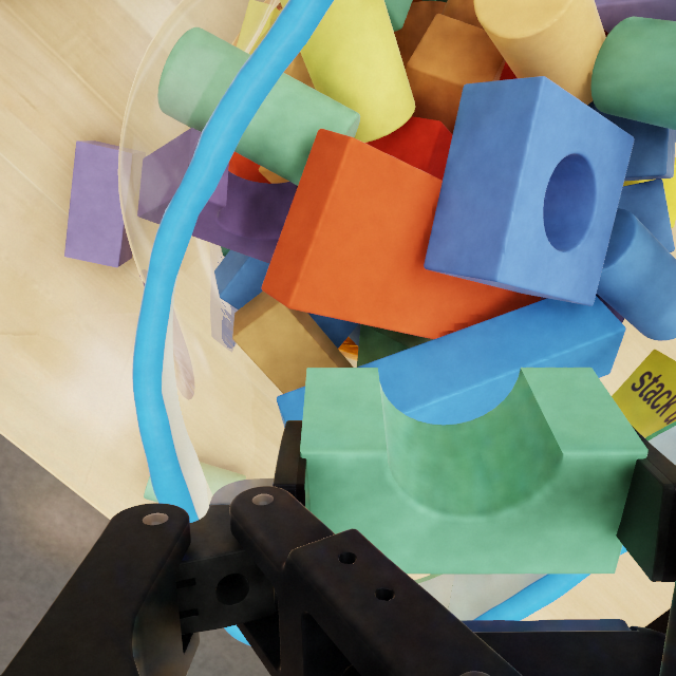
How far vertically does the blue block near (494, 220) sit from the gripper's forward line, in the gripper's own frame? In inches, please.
1.9 inches up.
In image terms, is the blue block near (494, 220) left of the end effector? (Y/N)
N.
